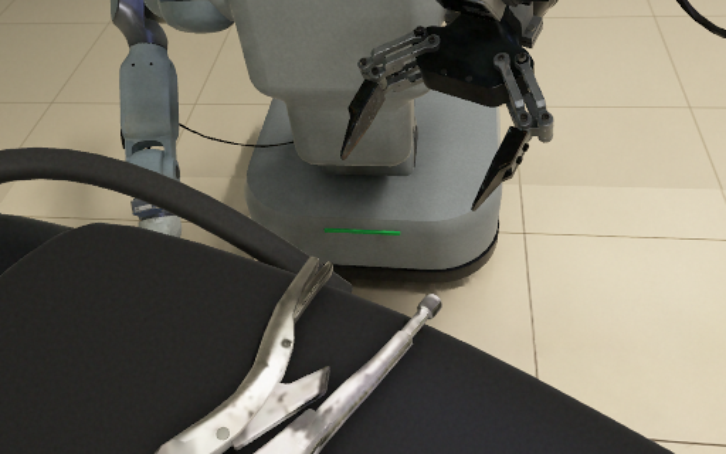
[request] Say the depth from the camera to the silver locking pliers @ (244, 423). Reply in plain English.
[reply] It's 12.0 inches away.
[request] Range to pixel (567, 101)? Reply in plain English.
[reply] Pixel (567, 101) sits about 70.3 inches away.
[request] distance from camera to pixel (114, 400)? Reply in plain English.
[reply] Maybe 12.9 inches.
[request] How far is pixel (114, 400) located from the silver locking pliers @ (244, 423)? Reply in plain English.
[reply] The distance is about 3.1 inches.
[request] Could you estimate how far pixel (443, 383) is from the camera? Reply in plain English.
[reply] I'd estimate 13.4 inches.
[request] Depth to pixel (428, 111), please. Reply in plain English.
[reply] I'd estimate 54.8 inches.
